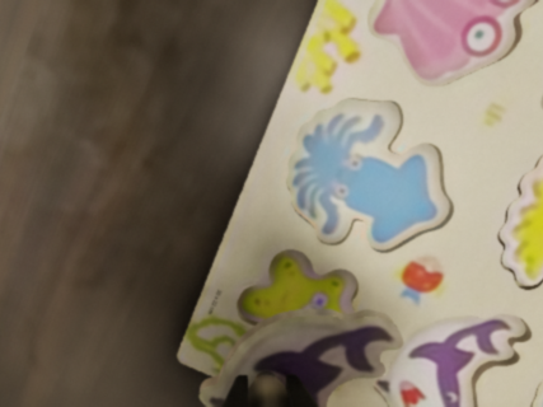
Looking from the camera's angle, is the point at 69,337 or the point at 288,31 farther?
the point at 69,337

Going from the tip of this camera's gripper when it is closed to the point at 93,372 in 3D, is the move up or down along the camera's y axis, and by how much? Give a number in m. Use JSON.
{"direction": "down", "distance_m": 0.026}

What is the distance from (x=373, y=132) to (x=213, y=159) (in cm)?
6.3

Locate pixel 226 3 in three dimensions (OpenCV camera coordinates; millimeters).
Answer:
(-17, -75, 126)

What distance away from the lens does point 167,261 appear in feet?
0.484

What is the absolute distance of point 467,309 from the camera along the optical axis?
0.140 meters

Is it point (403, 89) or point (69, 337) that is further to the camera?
point (69, 337)

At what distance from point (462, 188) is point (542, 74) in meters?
0.046

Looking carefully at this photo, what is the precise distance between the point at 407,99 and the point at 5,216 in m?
0.175

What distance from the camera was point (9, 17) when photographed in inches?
5.08

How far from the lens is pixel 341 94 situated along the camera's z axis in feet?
0.412

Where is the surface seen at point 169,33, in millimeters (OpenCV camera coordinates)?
(-39, -65, 129)

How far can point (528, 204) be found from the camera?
13.1 cm

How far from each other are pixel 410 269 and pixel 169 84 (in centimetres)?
12.0

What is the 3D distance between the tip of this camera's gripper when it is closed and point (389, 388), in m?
0.077

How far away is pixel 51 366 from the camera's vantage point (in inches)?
6.34

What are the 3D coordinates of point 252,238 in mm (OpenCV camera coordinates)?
(-8, 14, 137)

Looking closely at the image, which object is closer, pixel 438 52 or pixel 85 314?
pixel 438 52

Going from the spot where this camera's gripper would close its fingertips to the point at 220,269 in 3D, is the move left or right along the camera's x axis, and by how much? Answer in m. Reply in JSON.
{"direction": "left", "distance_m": 0.020}

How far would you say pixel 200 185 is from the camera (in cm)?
14.0

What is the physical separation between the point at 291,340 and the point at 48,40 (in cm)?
14.5

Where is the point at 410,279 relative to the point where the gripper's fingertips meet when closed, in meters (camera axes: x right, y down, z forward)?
(0.056, -0.026, 0.037)

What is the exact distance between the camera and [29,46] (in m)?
0.131

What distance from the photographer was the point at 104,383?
0.162m

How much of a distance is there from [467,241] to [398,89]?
0.063 m
